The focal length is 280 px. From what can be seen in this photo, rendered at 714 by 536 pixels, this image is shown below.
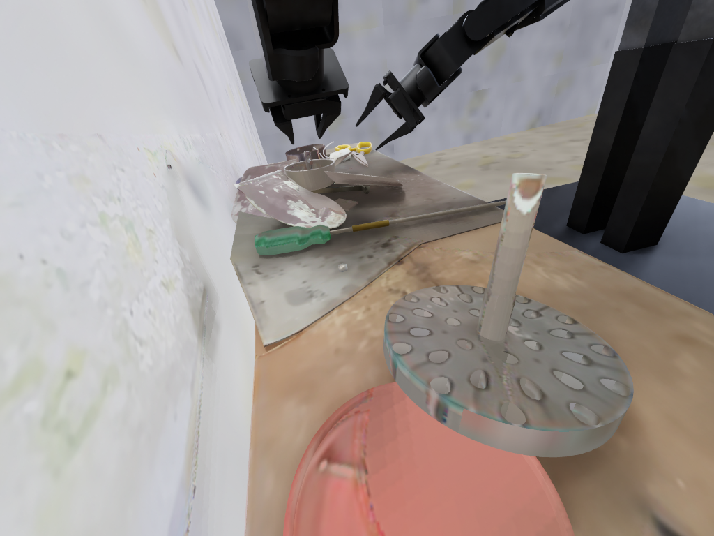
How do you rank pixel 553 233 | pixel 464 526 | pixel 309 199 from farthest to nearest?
pixel 553 233, pixel 309 199, pixel 464 526

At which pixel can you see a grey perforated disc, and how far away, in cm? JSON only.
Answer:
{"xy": [494, 343], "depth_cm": 16.5}

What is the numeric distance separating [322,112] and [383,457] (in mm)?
354

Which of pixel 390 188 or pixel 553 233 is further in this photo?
pixel 553 233

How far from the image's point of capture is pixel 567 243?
636mm

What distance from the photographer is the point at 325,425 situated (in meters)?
0.162

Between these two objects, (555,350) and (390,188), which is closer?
(555,350)

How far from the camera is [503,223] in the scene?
147 millimetres

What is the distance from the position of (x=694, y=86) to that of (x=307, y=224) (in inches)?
24.03

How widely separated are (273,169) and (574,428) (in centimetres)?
54.9

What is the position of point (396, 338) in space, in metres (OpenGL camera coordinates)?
(0.024, -0.043, -0.169)

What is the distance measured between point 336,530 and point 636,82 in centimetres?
76.4

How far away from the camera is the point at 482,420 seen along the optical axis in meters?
0.121

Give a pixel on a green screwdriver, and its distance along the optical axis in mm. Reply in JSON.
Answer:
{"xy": [306, 236], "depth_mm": 353}

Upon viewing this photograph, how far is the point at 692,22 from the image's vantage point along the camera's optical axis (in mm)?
403

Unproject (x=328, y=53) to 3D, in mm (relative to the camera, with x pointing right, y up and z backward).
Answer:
(-35, 258, -335)

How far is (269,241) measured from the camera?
1.143 feet

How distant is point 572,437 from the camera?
0.378ft

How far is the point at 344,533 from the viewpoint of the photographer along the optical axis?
127 mm

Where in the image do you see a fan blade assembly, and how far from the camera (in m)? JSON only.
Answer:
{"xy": [279, 187], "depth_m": 0.429}
